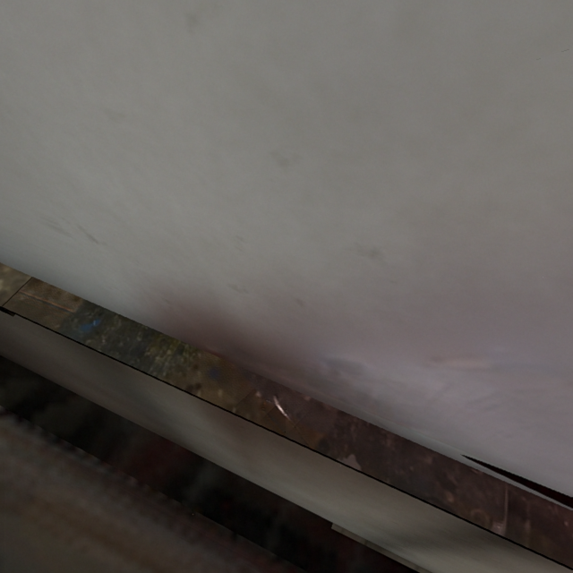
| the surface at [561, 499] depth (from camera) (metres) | 0.33 |
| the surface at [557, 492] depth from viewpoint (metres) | 0.33 |
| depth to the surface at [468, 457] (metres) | 0.35 |
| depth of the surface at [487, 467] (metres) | 0.35 |
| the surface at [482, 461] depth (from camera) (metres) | 0.35 |
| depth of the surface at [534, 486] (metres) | 0.34 |
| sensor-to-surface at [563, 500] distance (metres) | 0.33 |
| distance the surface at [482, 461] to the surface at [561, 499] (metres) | 0.07 |
